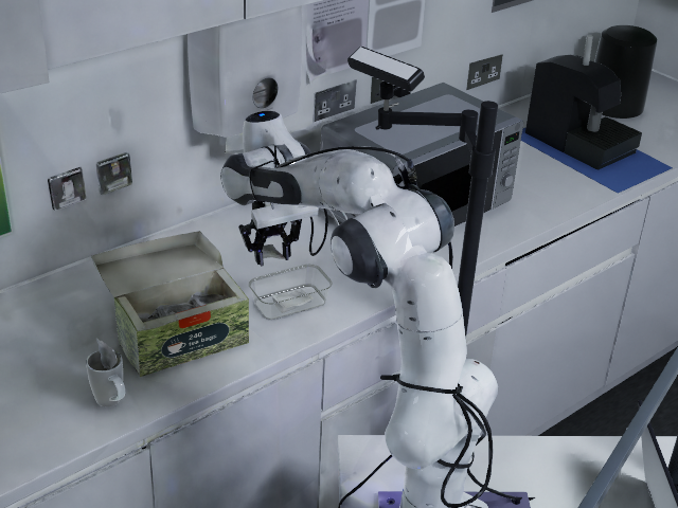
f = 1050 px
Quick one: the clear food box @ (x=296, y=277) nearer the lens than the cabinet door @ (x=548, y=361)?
Yep.
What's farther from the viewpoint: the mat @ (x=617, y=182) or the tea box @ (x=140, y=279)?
The mat.
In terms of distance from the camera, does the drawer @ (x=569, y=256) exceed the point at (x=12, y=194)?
Yep.
